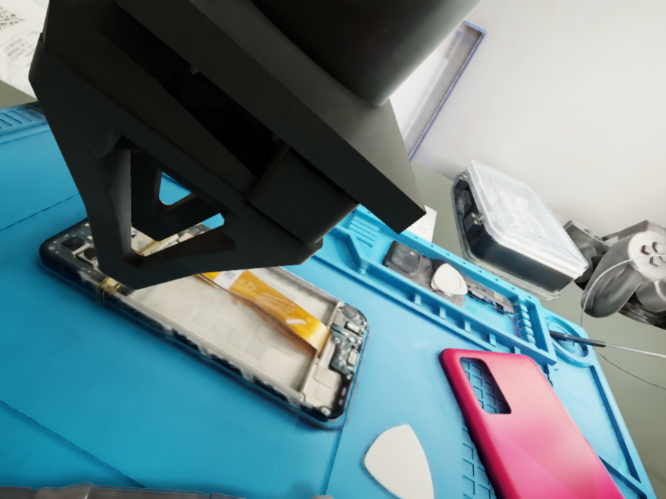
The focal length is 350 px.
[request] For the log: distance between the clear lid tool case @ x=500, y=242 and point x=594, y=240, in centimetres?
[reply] 16.4 centimeters.
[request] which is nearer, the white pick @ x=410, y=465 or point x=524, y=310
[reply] The white pick @ x=410, y=465.
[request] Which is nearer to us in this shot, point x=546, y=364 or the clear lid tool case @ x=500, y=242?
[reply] Point x=546, y=364.
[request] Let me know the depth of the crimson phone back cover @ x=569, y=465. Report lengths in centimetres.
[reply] 19.0 centimeters.
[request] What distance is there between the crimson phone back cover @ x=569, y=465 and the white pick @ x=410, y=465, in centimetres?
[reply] 9.2 centimeters.
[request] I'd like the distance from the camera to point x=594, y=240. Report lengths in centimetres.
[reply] 39.4 centimeters.
